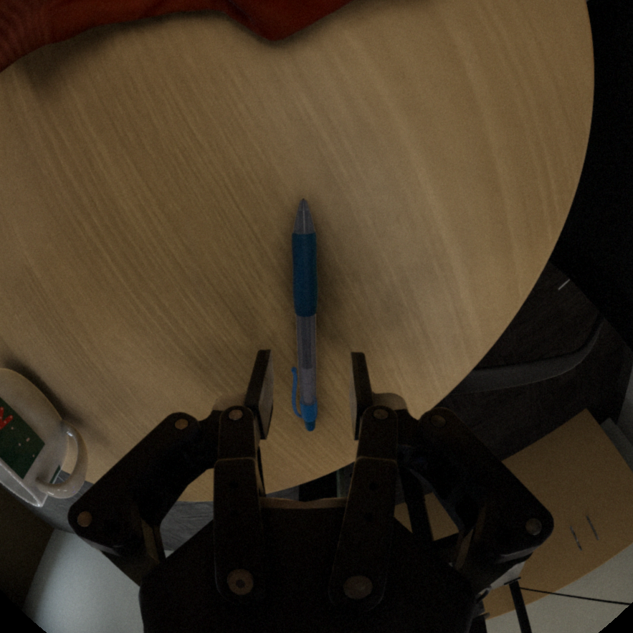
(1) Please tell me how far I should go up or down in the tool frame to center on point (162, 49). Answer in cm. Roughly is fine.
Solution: Up by 15 cm
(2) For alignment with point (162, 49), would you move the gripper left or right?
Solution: Left
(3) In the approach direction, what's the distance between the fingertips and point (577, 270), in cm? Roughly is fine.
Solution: 20 cm
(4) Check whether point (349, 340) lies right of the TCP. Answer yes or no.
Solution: Yes
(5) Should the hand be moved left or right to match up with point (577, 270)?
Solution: Right
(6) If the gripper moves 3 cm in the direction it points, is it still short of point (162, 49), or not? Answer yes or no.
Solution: No
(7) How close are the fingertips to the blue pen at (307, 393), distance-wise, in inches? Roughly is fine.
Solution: 1 in
